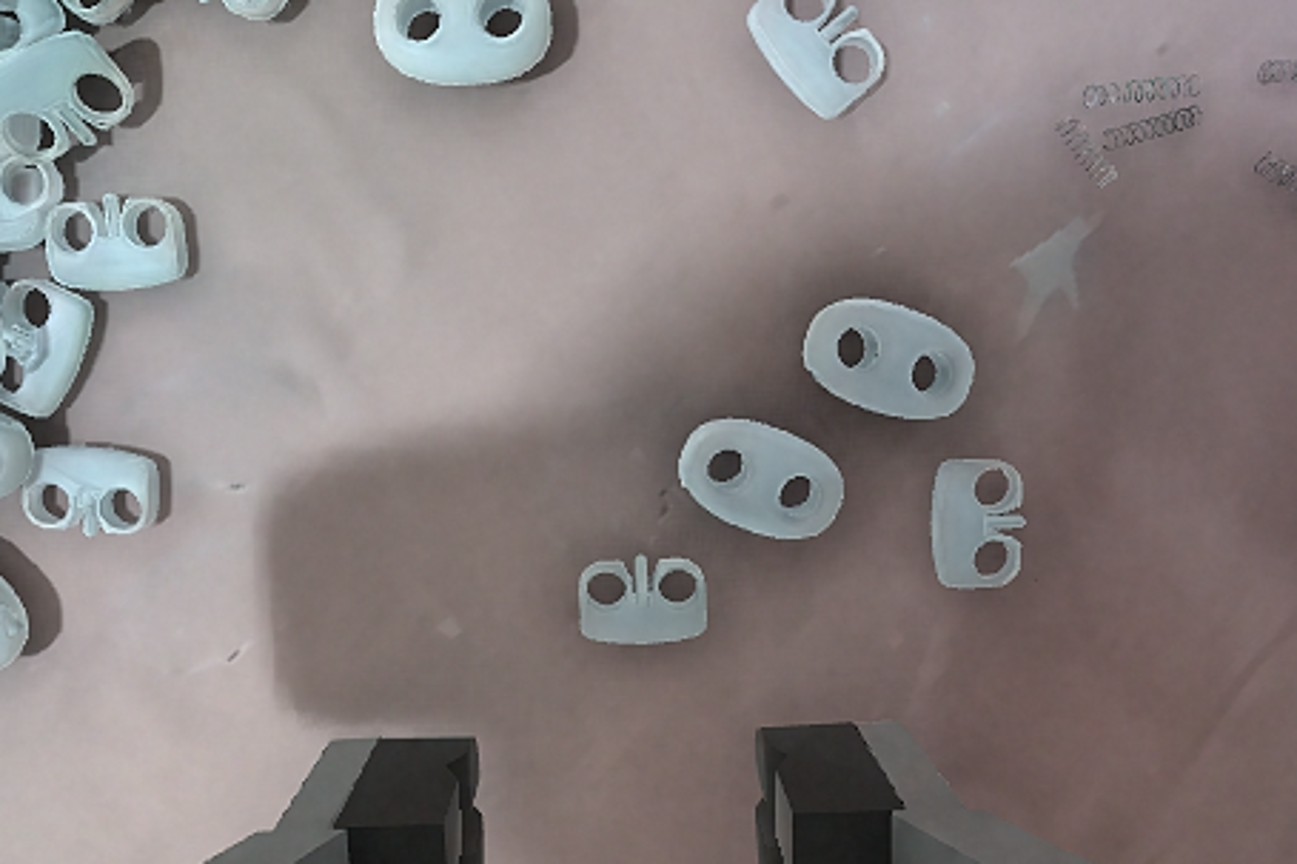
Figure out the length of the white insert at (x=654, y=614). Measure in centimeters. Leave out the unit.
1.8
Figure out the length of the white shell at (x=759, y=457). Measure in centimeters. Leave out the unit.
2.1
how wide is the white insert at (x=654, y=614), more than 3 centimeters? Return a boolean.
False
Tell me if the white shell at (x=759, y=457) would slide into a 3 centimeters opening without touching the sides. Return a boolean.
True
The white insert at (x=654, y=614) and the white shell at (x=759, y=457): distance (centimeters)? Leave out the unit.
2.7
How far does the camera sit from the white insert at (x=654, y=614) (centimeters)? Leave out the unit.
11.2
